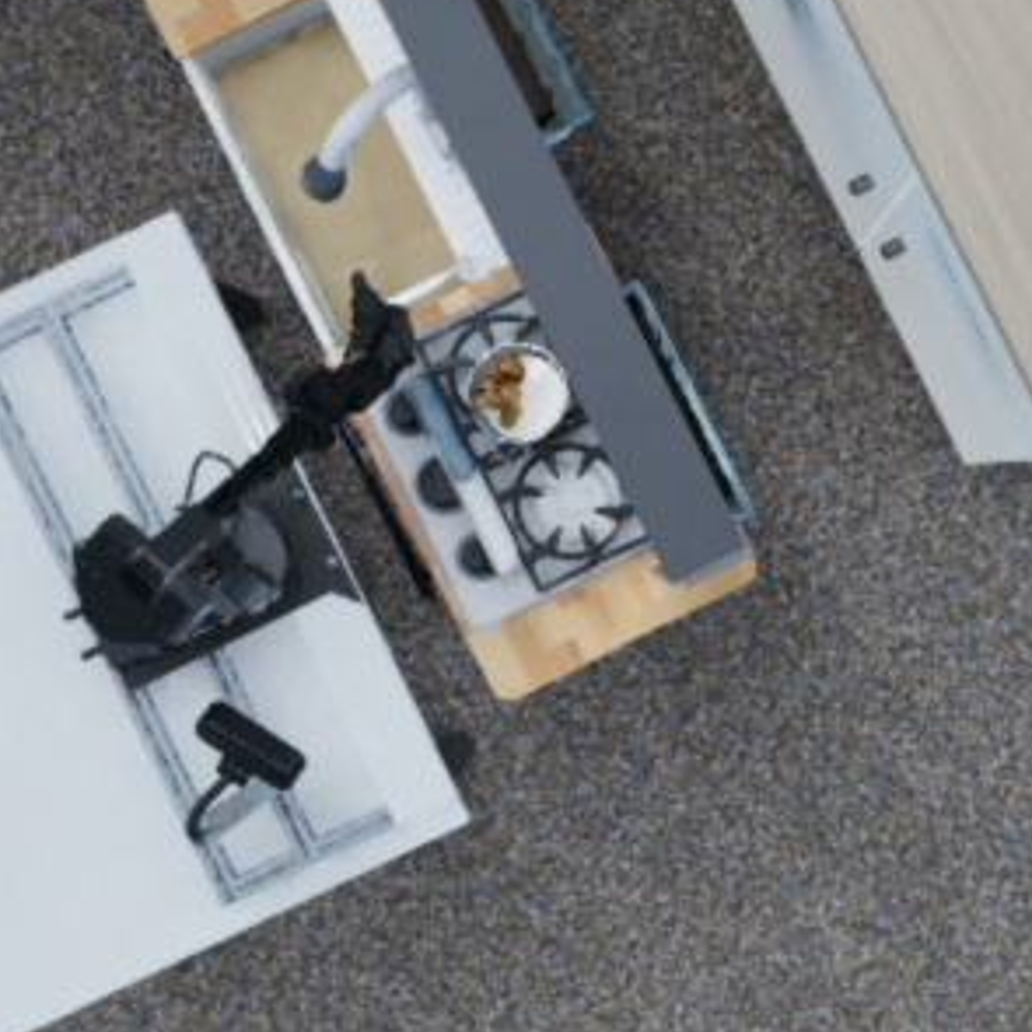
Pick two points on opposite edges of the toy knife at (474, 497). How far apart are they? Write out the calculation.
True size ≈ 20.3 cm
Edges: (413, 378), (510, 566)
Size in the image = √((510 − 413)² + (566 − 378)²) = 212 px
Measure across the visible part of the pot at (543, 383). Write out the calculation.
True size ≈ 9.8 cm
Edges: (479, 362), (550, 433)
Size in the image = √((550 − 479)² + (433 − 362)²) = 100 px
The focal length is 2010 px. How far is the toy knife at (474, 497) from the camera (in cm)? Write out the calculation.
Distance = focal length × true size ÷ size in the image = 2010 × 20.3 ÷ 212 = 192.5 cm
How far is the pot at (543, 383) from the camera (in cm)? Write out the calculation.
Distance = focal length × true size ÷ size in the image = 2010 × 9.8 ÷ 100 = 197.0 cm
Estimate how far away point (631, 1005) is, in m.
2.500
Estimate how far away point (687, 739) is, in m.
2.496
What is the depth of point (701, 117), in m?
2.487
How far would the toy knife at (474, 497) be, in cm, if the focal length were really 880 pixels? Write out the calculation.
Distance = focal length × true size ÷ size in the image = 880 × 20.3 ÷ 212 = 84.3 cm
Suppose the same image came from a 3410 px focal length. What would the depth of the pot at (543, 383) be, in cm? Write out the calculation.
Distance = focal length × true size ÷ size in the image = 3410 × 9.8 ÷ 100 = 334.2 cm
